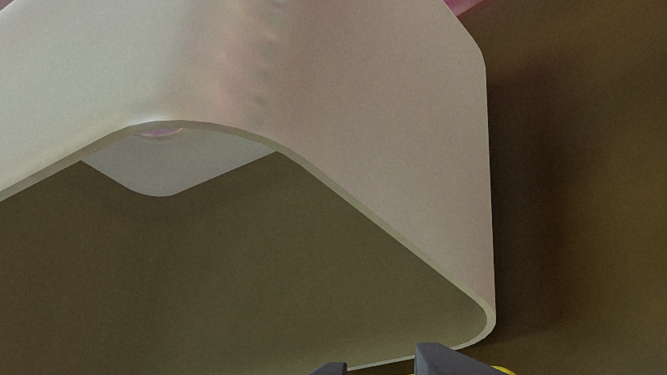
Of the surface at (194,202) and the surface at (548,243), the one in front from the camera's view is the surface at (548,243).
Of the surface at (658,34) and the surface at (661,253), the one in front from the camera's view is the surface at (661,253).
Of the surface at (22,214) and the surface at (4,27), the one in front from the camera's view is the surface at (4,27).
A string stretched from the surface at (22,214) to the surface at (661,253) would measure 211 mm.
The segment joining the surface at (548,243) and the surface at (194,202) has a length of 155 mm.
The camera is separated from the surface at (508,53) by 222 mm.
